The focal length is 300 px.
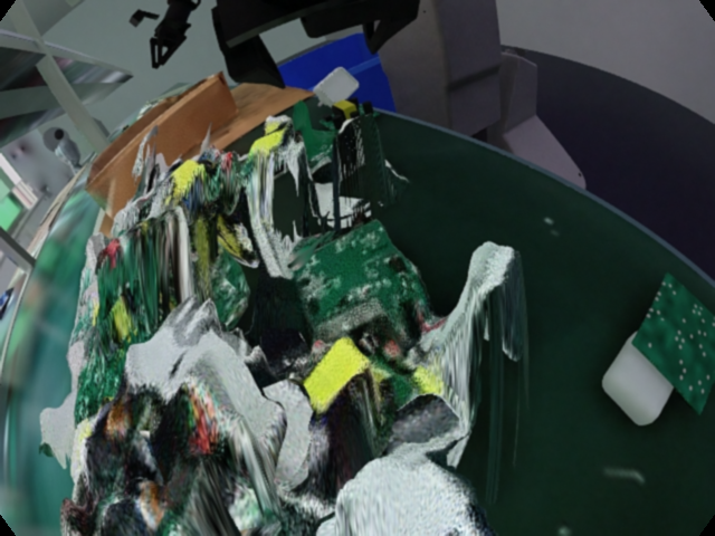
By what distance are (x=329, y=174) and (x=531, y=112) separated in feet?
2.362

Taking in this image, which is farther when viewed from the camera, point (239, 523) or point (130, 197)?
point (130, 197)

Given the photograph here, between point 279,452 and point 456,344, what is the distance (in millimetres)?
62

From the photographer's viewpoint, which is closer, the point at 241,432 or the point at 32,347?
the point at 241,432

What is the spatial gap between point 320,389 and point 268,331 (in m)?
0.054

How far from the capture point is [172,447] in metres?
0.055

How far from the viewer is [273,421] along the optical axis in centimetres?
7.6

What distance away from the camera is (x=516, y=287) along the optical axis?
3.64 inches

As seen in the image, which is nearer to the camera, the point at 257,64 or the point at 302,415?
the point at 302,415

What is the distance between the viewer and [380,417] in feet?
0.286

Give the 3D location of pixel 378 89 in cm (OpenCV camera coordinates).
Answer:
(5.1, -44.0, 64.8)

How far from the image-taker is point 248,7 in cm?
11.1

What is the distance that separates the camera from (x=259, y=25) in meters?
0.112

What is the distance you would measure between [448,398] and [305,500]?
55mm

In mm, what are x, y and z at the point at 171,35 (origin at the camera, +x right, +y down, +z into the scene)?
(-387, -485, 402)

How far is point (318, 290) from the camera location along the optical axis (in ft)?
0.436

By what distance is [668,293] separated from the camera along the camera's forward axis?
0.252 feet
